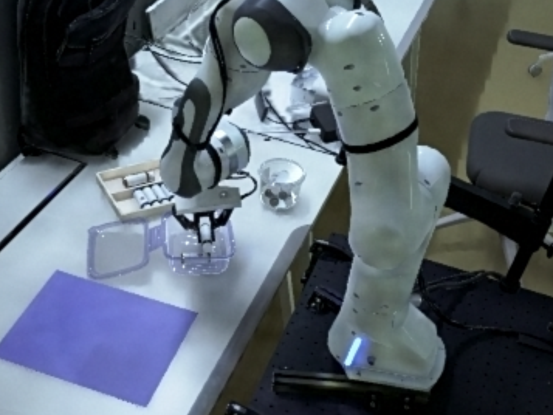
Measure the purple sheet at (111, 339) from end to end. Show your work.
Real span: about 32.4 cm
Edge pixels: (24, 310), (171, 360)
Apparent span = sqrt((171 - 24)^2 + (360 - 310)^2) = 155 px
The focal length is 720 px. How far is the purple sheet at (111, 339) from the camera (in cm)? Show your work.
Depth = focal length * real span / apparent span = 720 * 32.4 / 155 = 150.5 cm
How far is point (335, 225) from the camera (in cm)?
287.0
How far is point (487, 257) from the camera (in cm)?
280.4
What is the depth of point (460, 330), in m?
1.468
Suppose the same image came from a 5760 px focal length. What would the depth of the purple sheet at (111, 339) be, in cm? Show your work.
Depth = focal length * real span / apparent span = 5760 * 32.4 / 155 = 1204.0 cm
